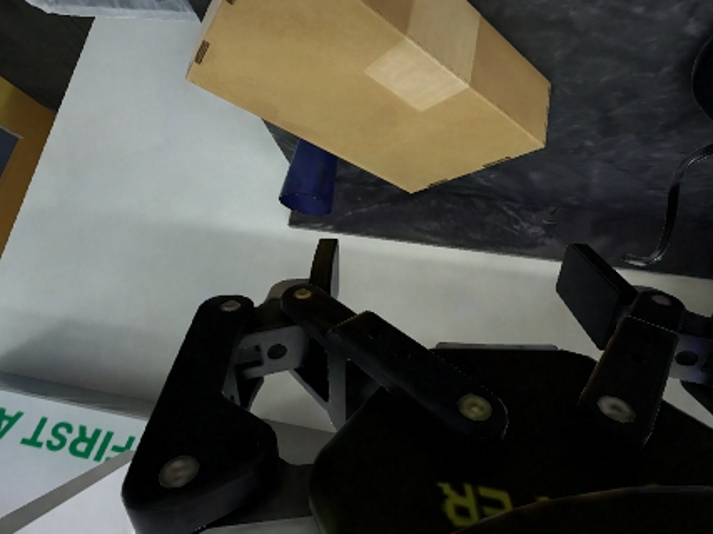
So which is further, the surface at (304,201) or the surface at (102,186)?
(A) the surface at (304,201)
(B) the surface at (102,186)
Answer: B
which is nearer, the surface at (535,17) or the surface at (182,256)
(A) the surface at (535,17)
(B) the surface at (182,256)
Answer: A
So how much further back is the surface at (249,374) than the surface at (570,397), then?
(A) 0.03 meters
(B) 0.06 meters
Answer: A
Where along the depth axis is the surface at (495,19), counting from the camera?
(A) 0.10 meters
(B) 0.38 meters
(C) 0.19 meters
(D) 0.73 meters
Answer: B
